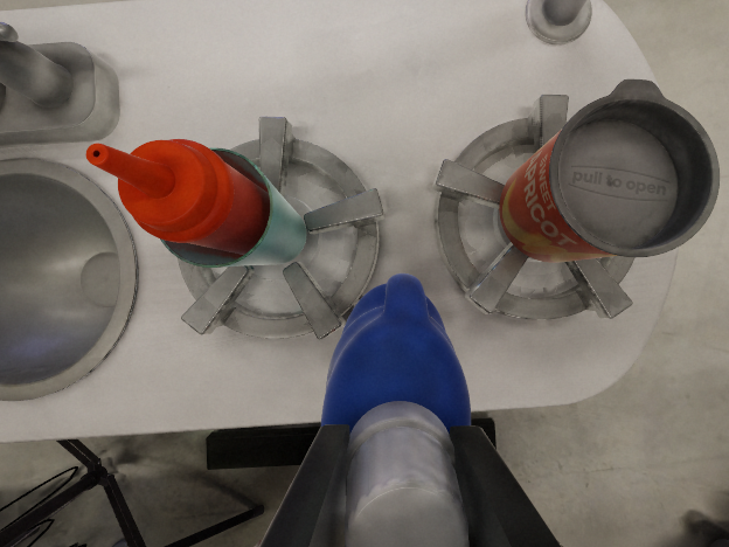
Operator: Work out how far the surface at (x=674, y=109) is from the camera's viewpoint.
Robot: approximately 4.1 in
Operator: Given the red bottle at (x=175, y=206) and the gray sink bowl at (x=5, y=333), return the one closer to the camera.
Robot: the red bottle
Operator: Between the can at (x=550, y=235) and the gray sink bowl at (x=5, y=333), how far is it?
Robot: approximately 15.3 in
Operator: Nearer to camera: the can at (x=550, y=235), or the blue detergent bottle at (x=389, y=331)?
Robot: the blue detergent bottle
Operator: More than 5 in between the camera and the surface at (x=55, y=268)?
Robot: yes
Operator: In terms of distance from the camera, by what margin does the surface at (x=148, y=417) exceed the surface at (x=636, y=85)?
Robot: approximately 4.1 in
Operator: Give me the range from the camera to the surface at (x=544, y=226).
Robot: approximately 4.8 in
